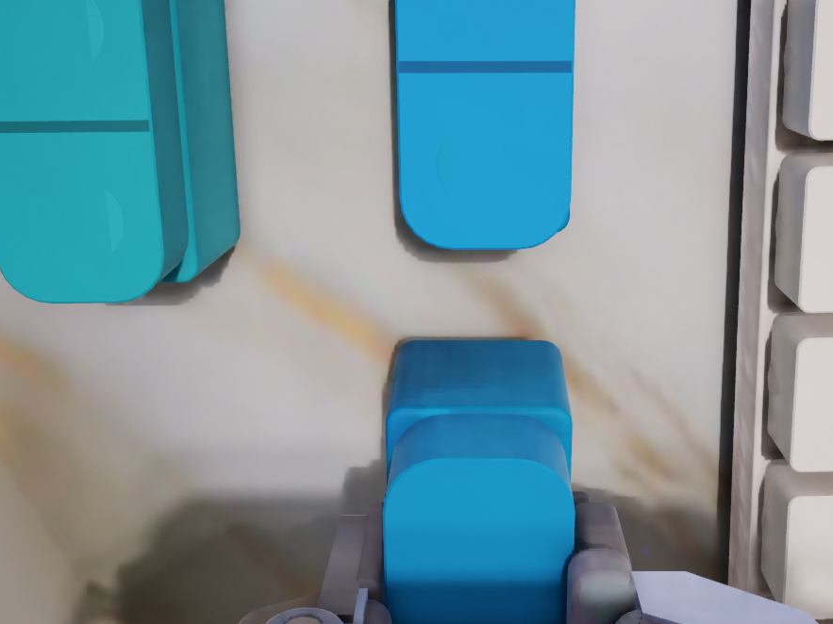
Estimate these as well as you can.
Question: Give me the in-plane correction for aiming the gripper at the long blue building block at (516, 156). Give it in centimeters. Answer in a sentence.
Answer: In its own frame, the gripper should go toward the long blue building block at (516, 156) by 0.6 centimeters to the right and 7.1 centimeters up.

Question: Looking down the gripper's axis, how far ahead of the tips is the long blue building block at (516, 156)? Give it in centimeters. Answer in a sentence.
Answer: In the pointing direction, the distance still to close between the jaws and the long blue building block at (516, 156) is 0.9 centimeters.

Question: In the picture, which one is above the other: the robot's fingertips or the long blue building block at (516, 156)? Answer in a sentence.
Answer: The long blue building block at (516, 156) appears above the robot's fingertips in the picture.

